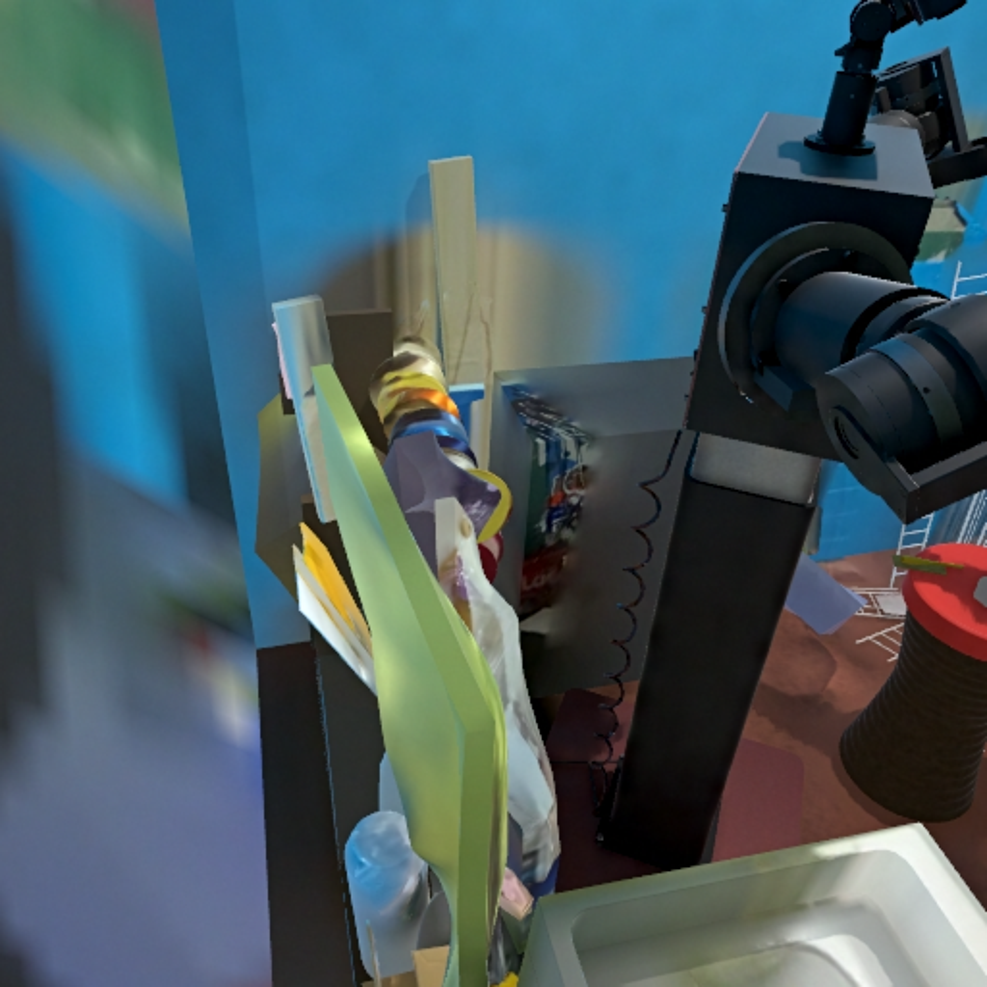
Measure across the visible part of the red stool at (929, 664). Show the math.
Actual size ≈ 51.0 cm
Edge pixels: (897, 815), (955, 544)
Size in pixels = √((955 − 897)² + (815 − 544)²) = 277 px
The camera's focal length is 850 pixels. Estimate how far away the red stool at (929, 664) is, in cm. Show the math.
Distance from the camera = focal length × actual size ÷ size in pixels = 850 × 51.0 ÷ 277 = 156.5 cm
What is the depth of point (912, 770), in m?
1.510
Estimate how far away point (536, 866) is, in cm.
90.7
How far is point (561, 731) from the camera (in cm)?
162.9
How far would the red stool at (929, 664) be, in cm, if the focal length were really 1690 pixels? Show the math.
Distance from the camera = focal length × actual size ÷ size in pixels = 1690 × 51.0 ÷ 277 = 311.2 cm
